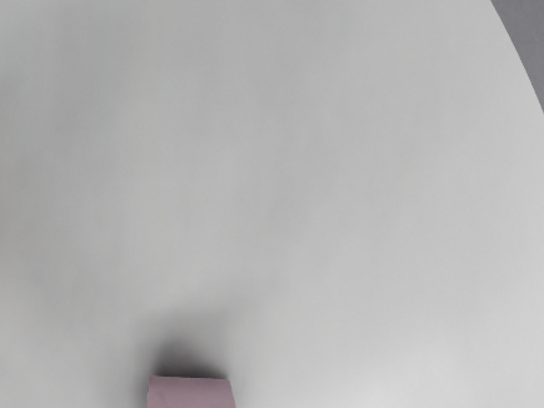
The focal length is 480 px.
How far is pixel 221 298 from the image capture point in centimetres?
19.2

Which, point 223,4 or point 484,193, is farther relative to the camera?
point 484,193

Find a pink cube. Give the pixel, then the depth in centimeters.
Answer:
(188, 406), 16.3 centimeters

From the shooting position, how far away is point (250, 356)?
0.20 meters

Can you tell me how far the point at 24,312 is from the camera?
0.17 m

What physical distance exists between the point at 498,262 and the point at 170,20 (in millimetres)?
181

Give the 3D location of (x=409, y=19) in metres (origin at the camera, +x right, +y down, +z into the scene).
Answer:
(0.064, -0.084, 0.204)

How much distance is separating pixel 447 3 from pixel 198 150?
0.449ft

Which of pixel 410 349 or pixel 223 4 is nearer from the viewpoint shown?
pixel 223 4

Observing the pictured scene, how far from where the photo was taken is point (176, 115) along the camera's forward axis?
185 mm

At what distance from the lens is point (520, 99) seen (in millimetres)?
218

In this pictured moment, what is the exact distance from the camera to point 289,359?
7.84 inches

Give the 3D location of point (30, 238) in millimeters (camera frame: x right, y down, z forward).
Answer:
(-95, 11, 174)

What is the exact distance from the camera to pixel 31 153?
173mm

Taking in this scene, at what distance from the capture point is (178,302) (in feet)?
0.62

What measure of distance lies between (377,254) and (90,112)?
5.15 inches

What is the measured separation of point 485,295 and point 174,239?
150 millimetres

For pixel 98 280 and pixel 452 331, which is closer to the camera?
pixel 98 280
